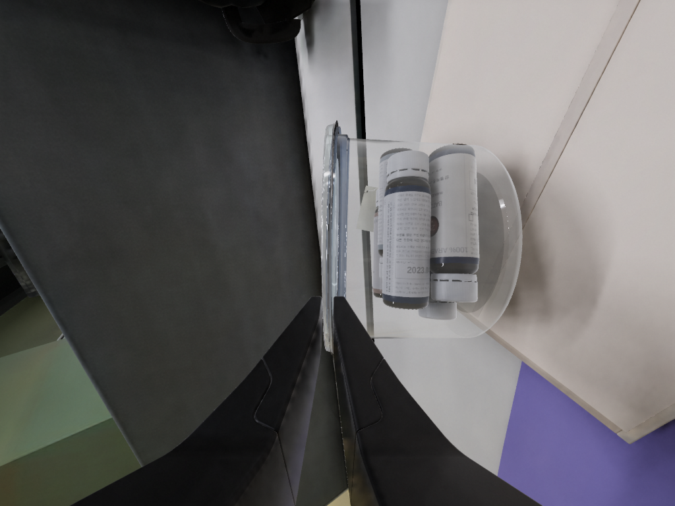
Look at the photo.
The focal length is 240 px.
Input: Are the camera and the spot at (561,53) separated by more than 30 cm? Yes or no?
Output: no
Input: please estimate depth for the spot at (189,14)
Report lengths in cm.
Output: 31.0
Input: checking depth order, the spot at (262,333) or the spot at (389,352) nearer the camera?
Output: spot at (389,352)
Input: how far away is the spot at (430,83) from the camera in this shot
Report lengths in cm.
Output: 19.5
